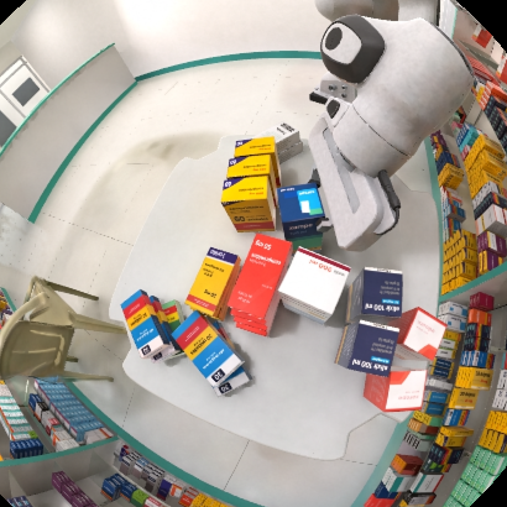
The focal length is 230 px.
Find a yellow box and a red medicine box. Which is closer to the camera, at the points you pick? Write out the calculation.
Yellow box: at (254, 217), depth ≈ 43.5 cm
Red medicine box: at (261, 266), depth ≈ 33.3 cm
Depths: 33.3 < 43.5
Answer: red medicine box
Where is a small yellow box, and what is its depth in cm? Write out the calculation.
Pixel: (199, 298)
Opposite edges: (200, 310), (226, 252)
Apparent size = √((226 − 200)² + (310 − 252)²) = 64 px
Actual size ≈ 11.3 cm
Depth = focal length × actual size / apparent size = 230 × 11.3 / 64 = 40.6 cm
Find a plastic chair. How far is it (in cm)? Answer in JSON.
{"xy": [43, 355], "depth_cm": 69.3}
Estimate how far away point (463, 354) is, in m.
0.53
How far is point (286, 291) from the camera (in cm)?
29.2
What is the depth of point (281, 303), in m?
0.42
